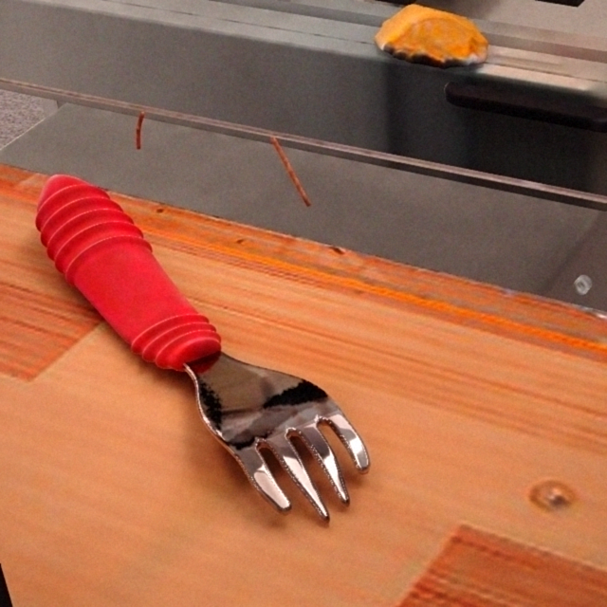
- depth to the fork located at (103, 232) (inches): 15.6
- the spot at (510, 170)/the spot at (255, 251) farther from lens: spot at (510, 170)
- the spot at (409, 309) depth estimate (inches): 14.9
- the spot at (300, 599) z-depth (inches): 11.8
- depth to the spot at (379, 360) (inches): 14.3
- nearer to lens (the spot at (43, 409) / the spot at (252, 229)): spot at (43, 409)
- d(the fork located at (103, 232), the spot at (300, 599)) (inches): 5.1
